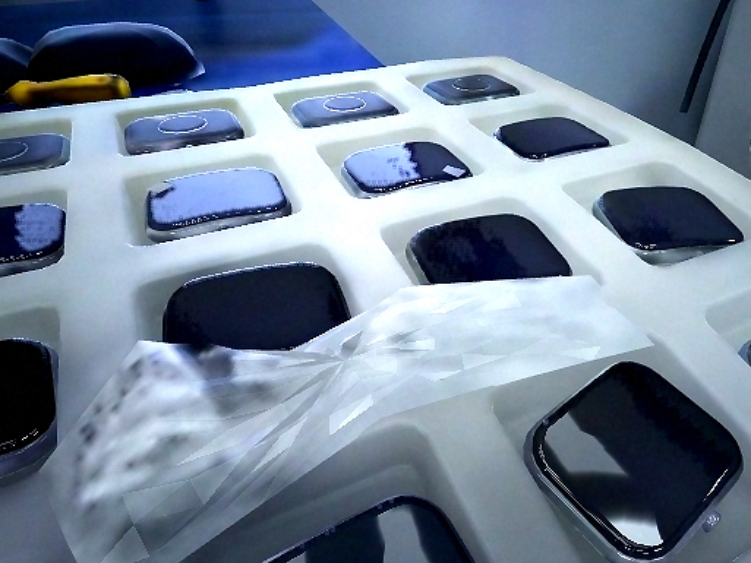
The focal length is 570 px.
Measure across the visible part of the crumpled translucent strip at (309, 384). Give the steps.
Physical span ≈ 12.4 cm
Opposite edges: (52, 510), (529, 277)
Apparent span = √((529 − 52)² + (510 − 277)²) = 531 px
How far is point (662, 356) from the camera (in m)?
0.162
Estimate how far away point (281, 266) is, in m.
0.172
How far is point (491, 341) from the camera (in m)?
0.146
